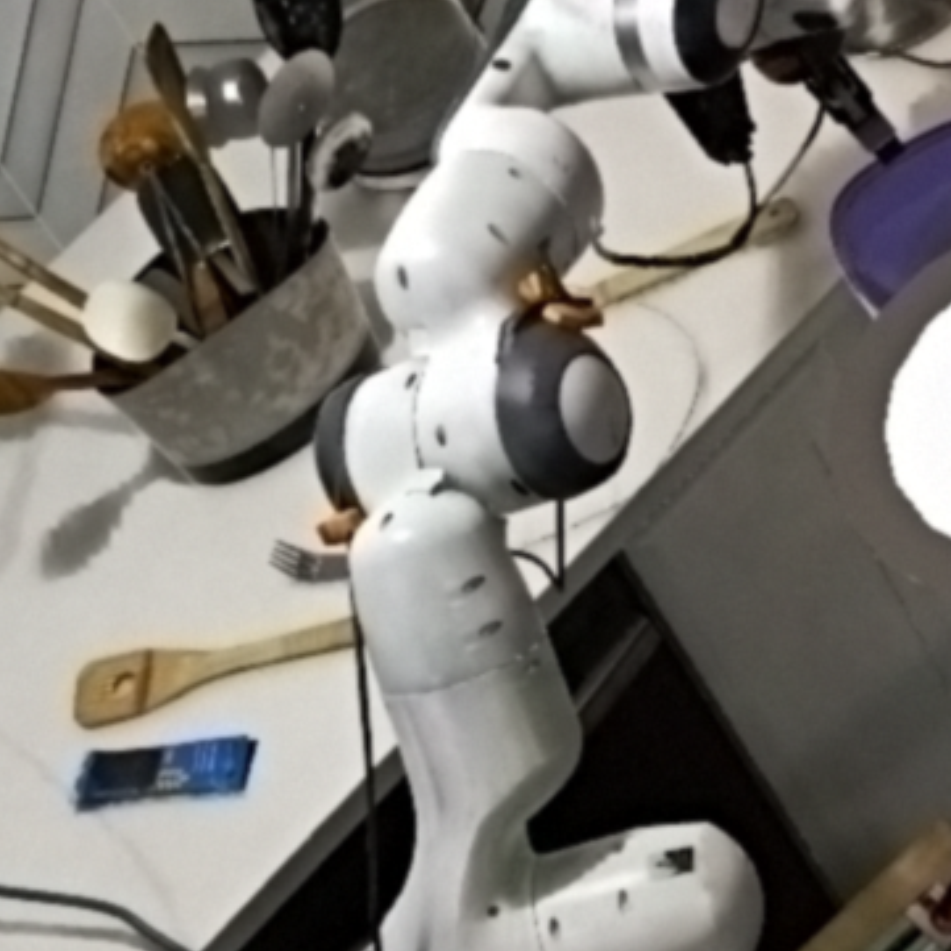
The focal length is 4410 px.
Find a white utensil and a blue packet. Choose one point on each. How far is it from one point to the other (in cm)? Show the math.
White utensil: pixel (146, 320), depth ~ 333.8 cm
Blue packet: pixel (214, 757), depth ~ 321.7 cm
Gap across the image ~ 32.5 cm
Depth gap = 333.8 - 321.7 = 12.1 cm
Distance = sqrt(gap across the image**2 + depth gap**2) = sqrt(32.5**2 + 12.1**2) = 34.7 cm
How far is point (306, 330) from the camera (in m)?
3.343
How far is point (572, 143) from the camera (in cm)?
287.7
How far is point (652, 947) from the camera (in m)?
2.735
